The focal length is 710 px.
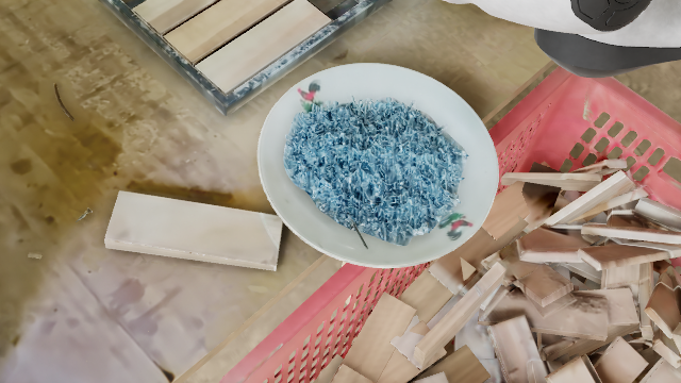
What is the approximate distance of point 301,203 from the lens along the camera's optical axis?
625 millimetres

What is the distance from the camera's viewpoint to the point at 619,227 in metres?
0.88

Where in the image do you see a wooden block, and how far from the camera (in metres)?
[662,233], 0.837 metres

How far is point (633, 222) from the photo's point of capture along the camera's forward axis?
2.933ft

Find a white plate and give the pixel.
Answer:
(271, 168)

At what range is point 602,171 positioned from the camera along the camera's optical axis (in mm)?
885

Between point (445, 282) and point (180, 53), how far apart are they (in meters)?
0.40

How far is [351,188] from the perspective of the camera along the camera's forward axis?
0.64 meters

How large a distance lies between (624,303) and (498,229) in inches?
6.64

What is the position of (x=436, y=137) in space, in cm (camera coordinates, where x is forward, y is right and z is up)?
(66.2, 9.0, 5.0)

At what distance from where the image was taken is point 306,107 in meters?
0.67

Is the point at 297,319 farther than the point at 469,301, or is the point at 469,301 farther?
the point at 469,301

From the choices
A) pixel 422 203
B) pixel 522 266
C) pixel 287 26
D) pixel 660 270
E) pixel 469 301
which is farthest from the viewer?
pixel 660 270

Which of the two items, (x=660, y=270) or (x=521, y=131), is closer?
(x=521, y=131)

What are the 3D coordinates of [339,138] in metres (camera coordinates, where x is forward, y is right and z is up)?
(0.656, 0.000, 0.049)

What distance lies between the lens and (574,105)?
0.89 meters

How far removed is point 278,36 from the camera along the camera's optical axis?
0.72 m

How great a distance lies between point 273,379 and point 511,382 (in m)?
0.28

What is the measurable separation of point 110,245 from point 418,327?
1.229 feet
